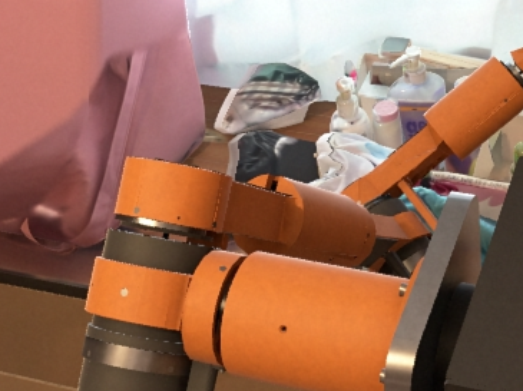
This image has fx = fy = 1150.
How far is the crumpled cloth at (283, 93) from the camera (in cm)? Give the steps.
Actual size: about 14.7 cm
Endpoints: (223, 102), (320, 88)
Apparent size = sqrt((320 - 223)^2 + (102 - 88)^2) = 98 px
Distance from the camera = focal length * actual size / apparent size = 1150 * 14.7 / 98 = 172.5 cm
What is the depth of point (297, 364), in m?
0.705
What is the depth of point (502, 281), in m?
0.632
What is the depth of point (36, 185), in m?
1.527
